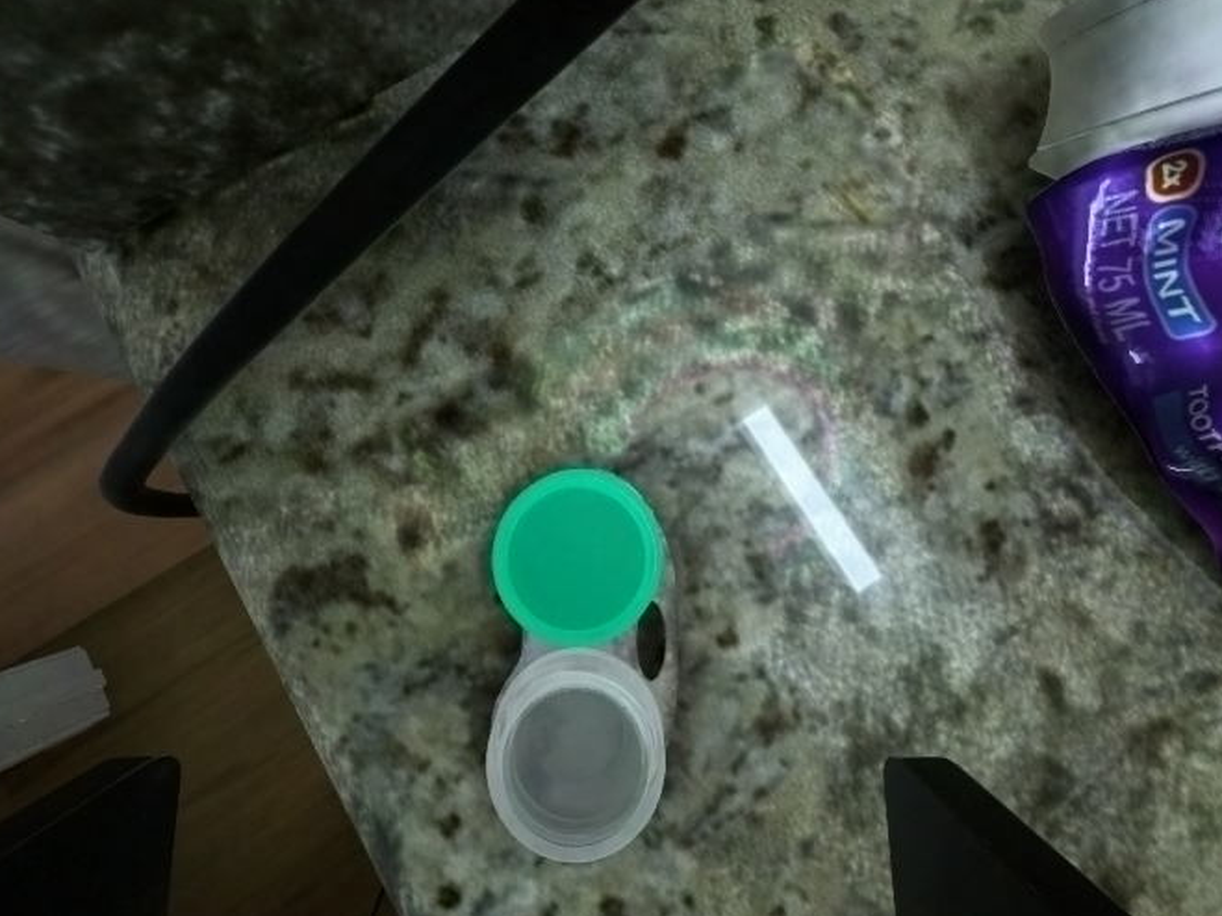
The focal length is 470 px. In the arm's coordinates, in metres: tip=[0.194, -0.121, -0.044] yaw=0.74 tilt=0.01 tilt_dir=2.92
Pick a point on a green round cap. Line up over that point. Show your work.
Green round cap: pixel (570, 555)
Where the gripper would land: (558, 723)
Offset right in the image ≈ 0.002 m
Offset up in the image ≈ 0.027 m
Image right, in the arm's axes = (cos(yaw), sin(yaw)) = (cos(0.74), sin(0.74)) = (0.738, 0.674)
Image up, in the arm's axes = (-sin(yaw), cos(yaw)) = (-0.674, 0.738)
Move = offset right × image right + offset up × image up = 0.002 × (0.738, 0.674) + 0.027 × (-0.674, 0.738) = (-0.017, 0.021) m
New position = tip + move = (0.194, -0.121) + (-0.017, 0.021) = (0.177, -0.100) m
Distance to move = √((-0.017)² + 0.021²) = 0.027 m
Lined up to begin with (within 0.02 m)? 0.027 ≥ 0.02, so no
